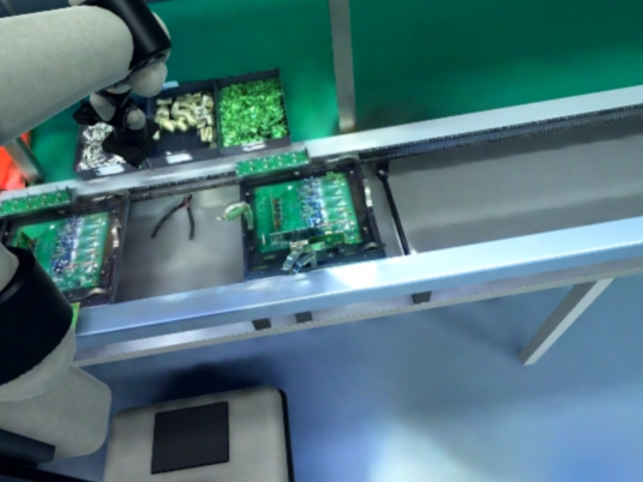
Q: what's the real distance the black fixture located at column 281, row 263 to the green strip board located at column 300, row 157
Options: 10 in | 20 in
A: 10 in
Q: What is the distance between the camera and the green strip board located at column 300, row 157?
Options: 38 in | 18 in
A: 38 in
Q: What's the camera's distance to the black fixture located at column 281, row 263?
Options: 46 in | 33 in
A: 33 in
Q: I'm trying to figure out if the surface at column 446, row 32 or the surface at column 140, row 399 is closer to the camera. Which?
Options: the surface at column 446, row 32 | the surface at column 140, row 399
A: the surface at column 446, row 32
